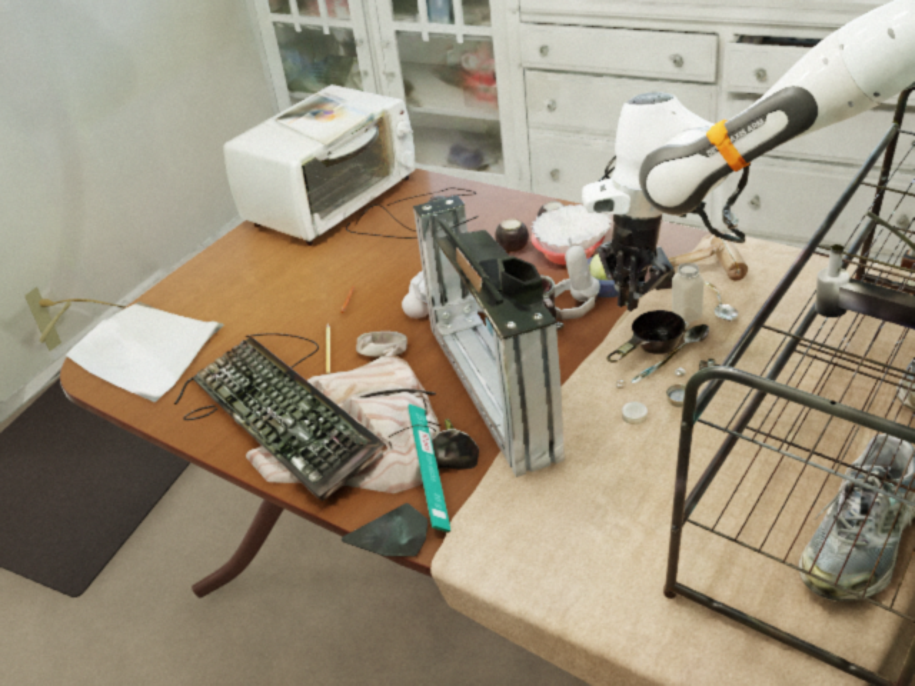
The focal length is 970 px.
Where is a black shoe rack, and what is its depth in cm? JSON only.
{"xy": [728, 373], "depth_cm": 98.9}
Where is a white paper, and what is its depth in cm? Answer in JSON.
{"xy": [142, 348], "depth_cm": 186.0}
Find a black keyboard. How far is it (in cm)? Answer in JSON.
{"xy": [278, 425], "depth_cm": 158.3}
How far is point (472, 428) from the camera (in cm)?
157.5
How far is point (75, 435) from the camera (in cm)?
286.6
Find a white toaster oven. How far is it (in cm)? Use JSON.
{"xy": [381, 152], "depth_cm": 216.0}
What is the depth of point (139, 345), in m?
1.869
